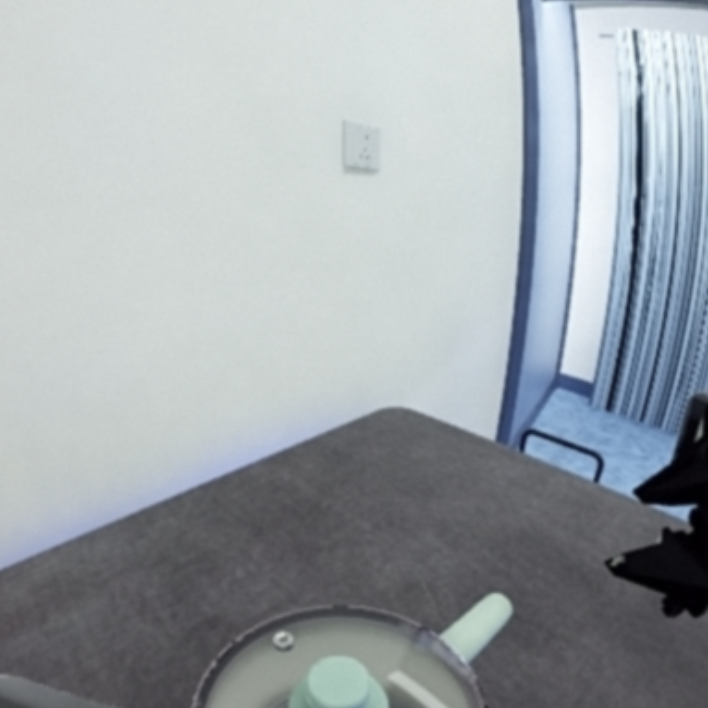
**Question:** depth from camera for point (28,559)
A rough figure will do.
**Answer:** 0.41m.

**Question:** Who's farther from the camera here, the green small pot @ (487,616) or point (309,104)?
**Answer:** Point (309,104).

**Question:** Where along the depth axis is point (163,559), counting from the camera? A rough figure will do.
**Answer:** 0.45m.

**Question:** Point (163,559) and the green small pot @ (487,616): distance? A rough figure will do.
**Answer:** 0.39m.

**Question:** Looking at this photo, is point (500,230) farther from the camera than point (54,161)? Answer yes or no.
**Answer:** Yes.

**Question:** Not the pixel distance, the real one: how far is point (204,65) from point (28,559)? A rough figure will do.
**Answer:** 0.70m.

**Question:** Taking depth into account, what's the distance between point (500,230) and point (26,366)? A rough figure will do.
**Answer:** 1.09m.

